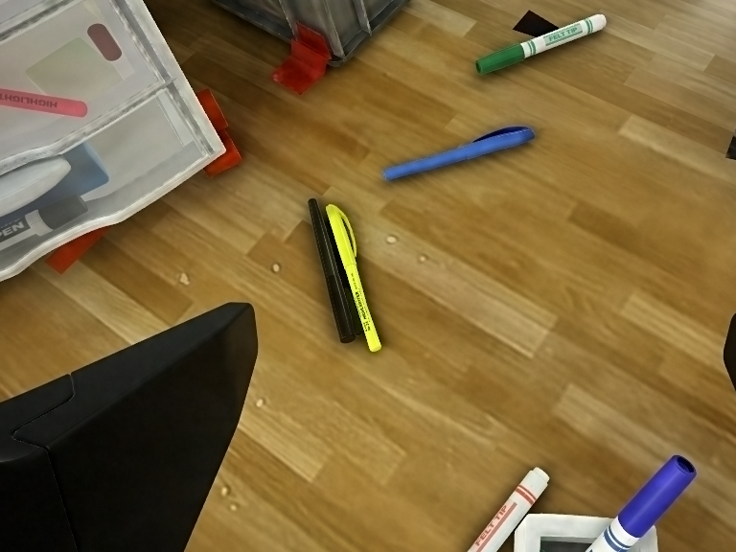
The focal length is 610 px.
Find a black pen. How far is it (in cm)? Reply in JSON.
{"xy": [350, 327], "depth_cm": 46.1}
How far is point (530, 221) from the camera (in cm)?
51.2
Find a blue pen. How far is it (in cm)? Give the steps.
Location: (392, 174)
Opposite edges: (384, 176), (466, 152)
Span in pixels = sqrt((466 - 384)**2 + (176 - 152)**2) = 85 px
Real span ~ 7.5 cm
Distance = focal length * real span / span in pixels = 610 * 7.5 / 85 = 53.8 cm
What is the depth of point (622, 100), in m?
0.569
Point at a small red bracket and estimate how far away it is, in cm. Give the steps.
Location: (312, 54)
Opposite edges: (289, 88), (317, 32)
Span in pixels = sqrt((317 - 289)**2 + (88 - 32)**2) = 63 px
Real span ~ 5.9 cm
Distance = focal length * real span / span in pixels = 610 * 5.9 / 63 = 57.1 cm
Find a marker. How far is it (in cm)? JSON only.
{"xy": [504, 517], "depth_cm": 39.3}
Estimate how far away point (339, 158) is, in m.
0.551
